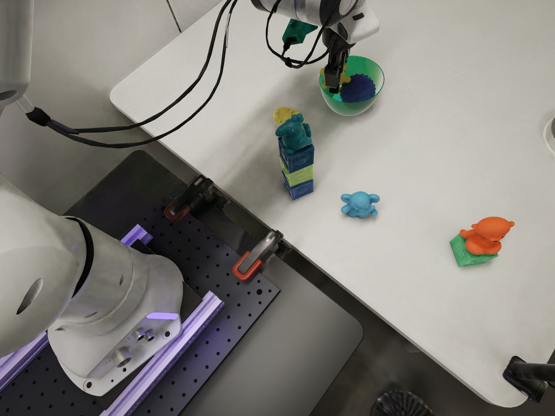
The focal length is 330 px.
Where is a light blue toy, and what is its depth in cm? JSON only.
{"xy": [360, 203], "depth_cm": 64.7}
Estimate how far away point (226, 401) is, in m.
0.507
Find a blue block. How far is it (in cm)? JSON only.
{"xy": [301, 191], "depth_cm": 73.6}
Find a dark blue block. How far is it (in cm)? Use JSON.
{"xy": [302, 157], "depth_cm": 63.3}
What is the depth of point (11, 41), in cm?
19.5
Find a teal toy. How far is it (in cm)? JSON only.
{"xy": [290, 132], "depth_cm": 57.8}
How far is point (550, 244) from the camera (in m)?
0.655
